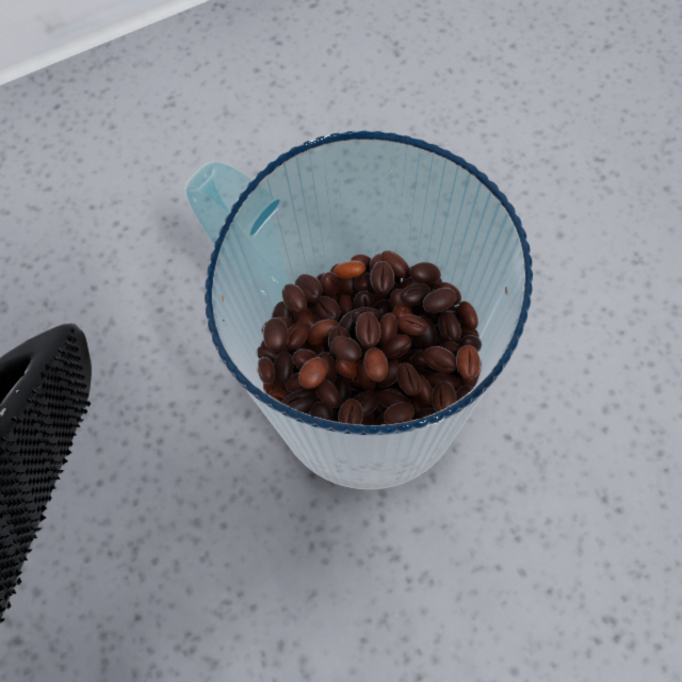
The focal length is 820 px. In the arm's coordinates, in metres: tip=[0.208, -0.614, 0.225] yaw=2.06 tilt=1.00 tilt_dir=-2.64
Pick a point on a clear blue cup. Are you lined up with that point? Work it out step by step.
Clear blue cup: pixel (319, 190)
Spot straight below the gripper: (383, 528)
Gap right in the image ~ -0.023 m
Gap up in the image ~ 0.084 m
Image right, in the arm's axes = (cos(yaw), sin(yaw)) = (cos(2.06), sin(2.06)) = (-0.470, 0.883)
Image up, in the arm's axes = (-sin(yaw), cos(yaw)) = (-0.883, -0.470)
Move = gap right * image right + gap up * image up = -0.023 * (-0.470, 0.883) + 0.084 * (-0.883, -0.470) = (-0.063, -0.060) m
New position = tip + move = (0.208, -0.614) + (-0.063, -0.060) = (0.145, -0.674) m
Distance to move = sqrt((-0.063)**2 + (-0.060)**2) = 0.087 m
Lined up (within 0.02 m)? 0.087 >= 0.02, so no
